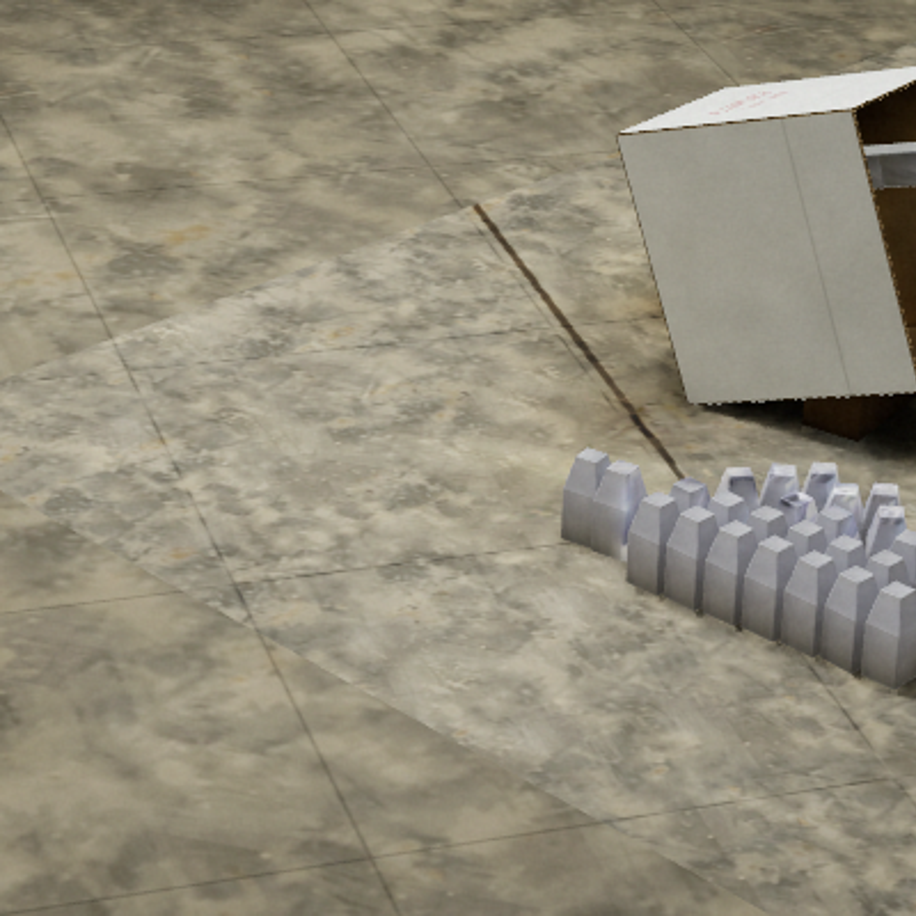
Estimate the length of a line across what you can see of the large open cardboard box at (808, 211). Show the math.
Actual size ≈ 44.5 cm
Edges: (782, 82), (847, 395)
Size in the image = sqrt((847 - 782)^2 + (395 - 82)^2) = 320 px
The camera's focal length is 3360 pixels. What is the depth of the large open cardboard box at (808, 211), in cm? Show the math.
Depth = focal length * actual size / size in the image = 3360 * 44.5 / 320 = 467.2 cm
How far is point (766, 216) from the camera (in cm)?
449.3
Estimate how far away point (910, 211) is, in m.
4.695
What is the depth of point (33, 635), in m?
4.037
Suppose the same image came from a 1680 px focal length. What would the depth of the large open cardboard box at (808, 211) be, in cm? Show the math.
Depth = focal length * actual size / size in the image = 1680 * 44.5 / 320 = 233.6 cm
